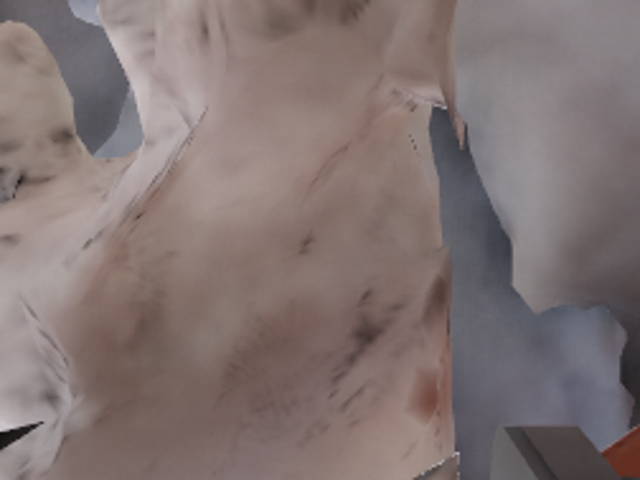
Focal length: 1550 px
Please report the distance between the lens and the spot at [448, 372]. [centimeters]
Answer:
It's 18.0 centimeters away.
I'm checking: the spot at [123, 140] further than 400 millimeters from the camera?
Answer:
No
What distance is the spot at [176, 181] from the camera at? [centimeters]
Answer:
Maybe 15.7 centimeters.
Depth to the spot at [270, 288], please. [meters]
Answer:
Maybe 0.167 meters.
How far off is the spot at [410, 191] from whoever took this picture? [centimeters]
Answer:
I'd say 17.3 centimeters.
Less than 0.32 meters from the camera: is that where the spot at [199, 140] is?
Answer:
Yes
